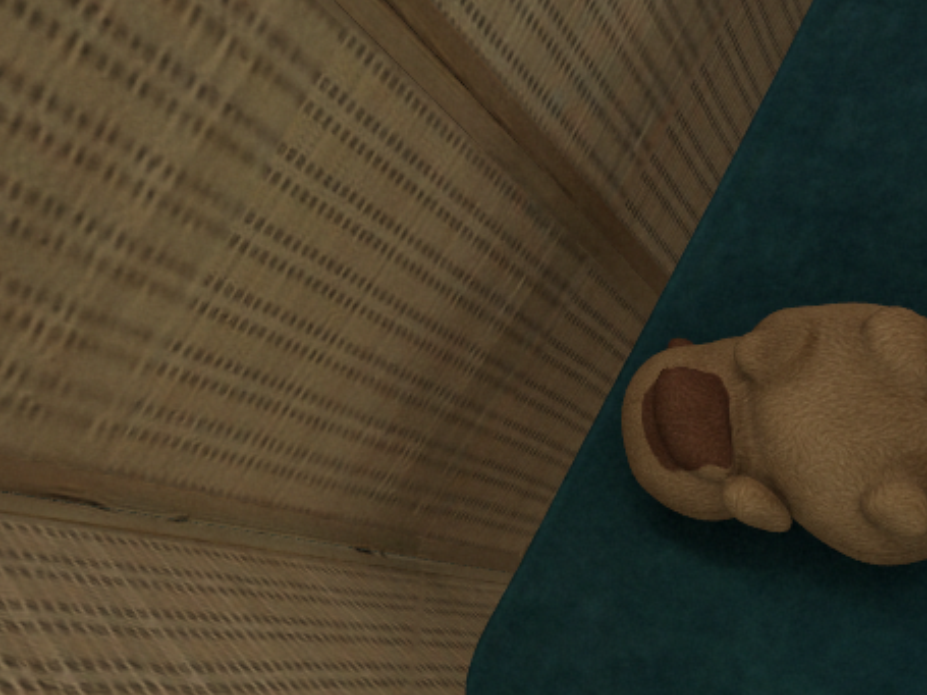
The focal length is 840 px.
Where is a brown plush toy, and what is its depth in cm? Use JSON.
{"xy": [891, 479], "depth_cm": 42.1}
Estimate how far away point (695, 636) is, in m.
0.549
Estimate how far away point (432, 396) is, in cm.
99.9
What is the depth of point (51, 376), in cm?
65.3
